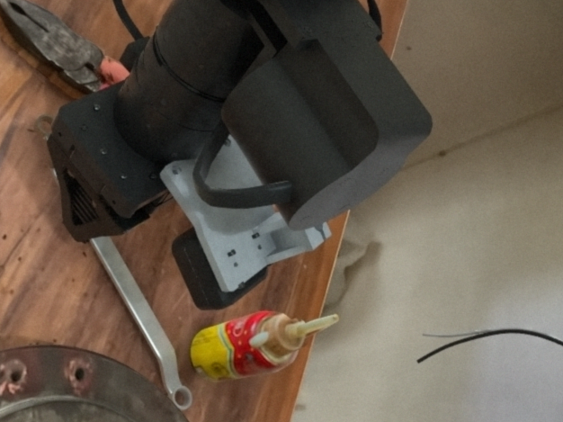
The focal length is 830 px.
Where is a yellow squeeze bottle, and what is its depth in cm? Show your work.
Location: (232, 342)
Opposite edges: (260, 311), (271, 373)
Apparent size = √((271 - 260)² + (373 - 311)²) = 63 px
Real size ≈ 3.7 cm
Distance = focal length · real size / apparent size = 830 · 3.7 / 63 = 48.7 cm
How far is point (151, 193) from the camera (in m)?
0.411
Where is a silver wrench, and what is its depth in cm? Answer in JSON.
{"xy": [163, 351], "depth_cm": 51.6}
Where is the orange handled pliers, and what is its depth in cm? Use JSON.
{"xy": [64, 56], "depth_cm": 55.2}
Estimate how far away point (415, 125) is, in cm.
32.3
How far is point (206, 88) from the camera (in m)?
0.380
